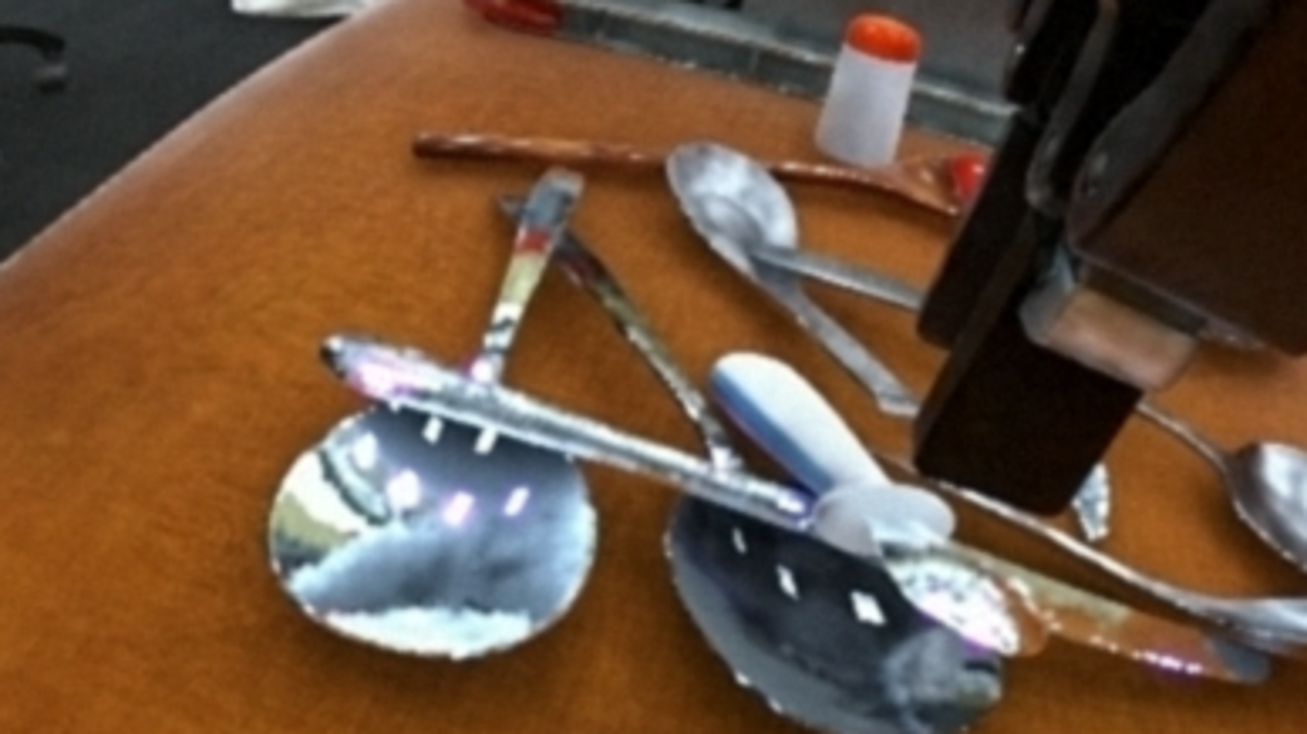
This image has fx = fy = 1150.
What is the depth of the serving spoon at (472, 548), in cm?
22.1
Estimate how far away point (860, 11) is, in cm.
48.3
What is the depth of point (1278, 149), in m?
0.077
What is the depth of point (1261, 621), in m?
0.251
